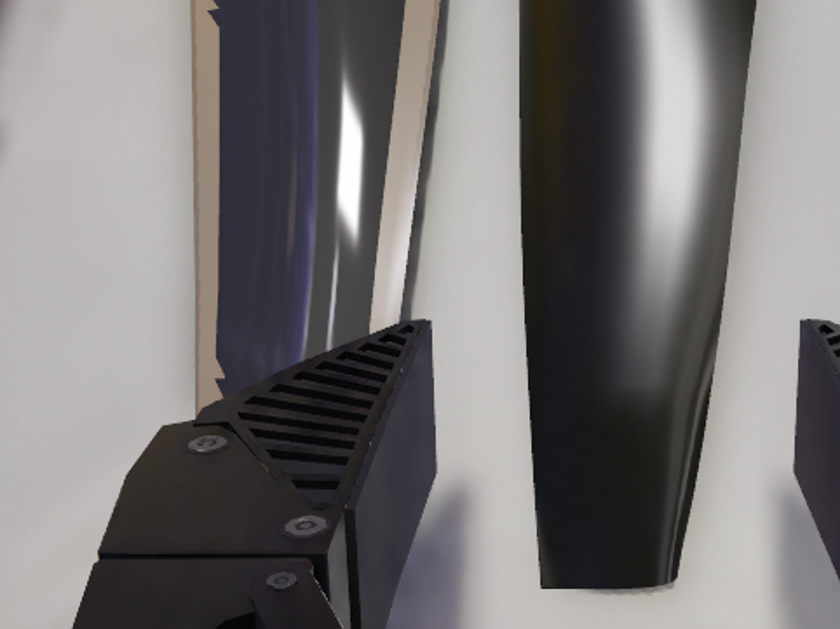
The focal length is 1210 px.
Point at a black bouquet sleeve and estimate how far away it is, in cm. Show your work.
Pixel: (645, 314)
Edges: (521, 232), (731, 232)
Size in pixels = 731 − 521 = 210 px
Actual size ≈ 4.7 cm
Depth = focal length × actual size ÷ size in pixels = 1210 × 4.7 ÷ 210 = 27.1 cm
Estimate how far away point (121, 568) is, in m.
0.12
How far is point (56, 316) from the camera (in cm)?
26.8
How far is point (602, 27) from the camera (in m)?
0.27
